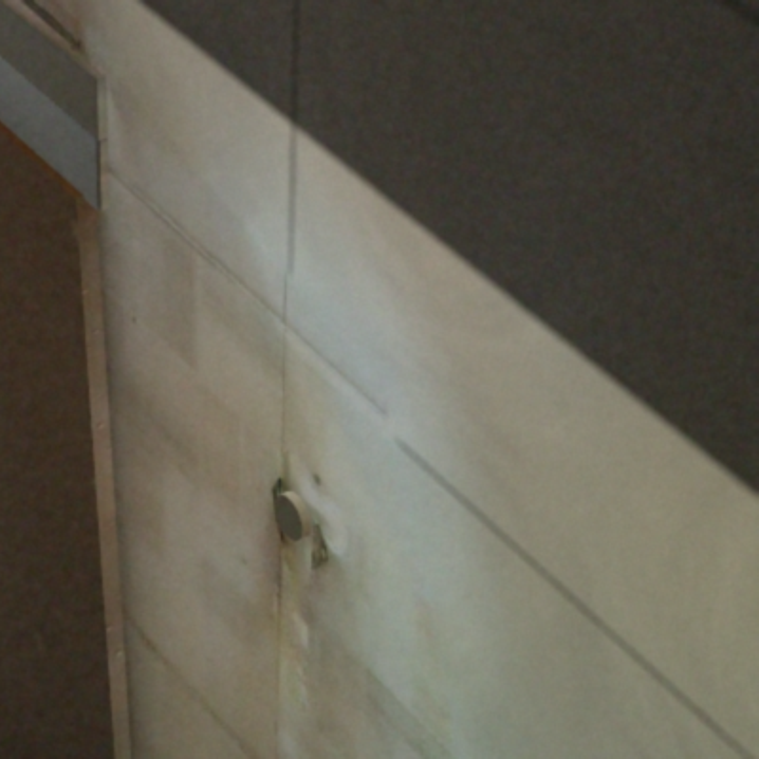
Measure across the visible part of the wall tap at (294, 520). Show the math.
Actual span ~ 2.4 cm
Edges: (281, 493), (304, 538)
Span in pixels = sqrt((304 - 281)**2 + (538 - 493)**2) = 51 px
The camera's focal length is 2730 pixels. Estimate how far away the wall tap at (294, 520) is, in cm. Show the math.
Depth = focal length * actual span / span in pixels = 2730 * 2.4 / 51 = 128.5 cm
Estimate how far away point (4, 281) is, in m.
1.524
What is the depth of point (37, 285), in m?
1.487
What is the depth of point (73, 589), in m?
1.586
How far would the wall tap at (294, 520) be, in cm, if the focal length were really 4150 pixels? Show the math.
Depth = focal length * actual span / span in pixels = 4150 * 2.4 / 51 = 195.3 cm
